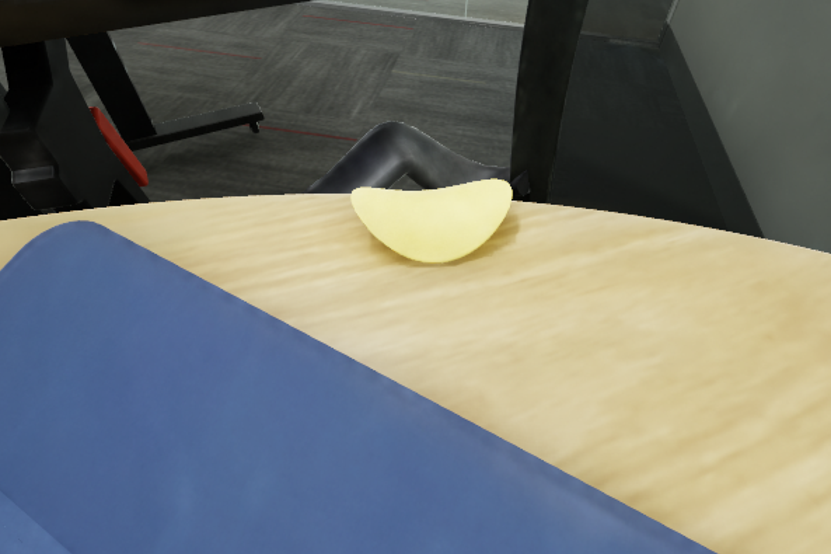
### Before the grasp: does the yellow chip at <444, 222> fit within a 0.02 metres grip aperture?
No

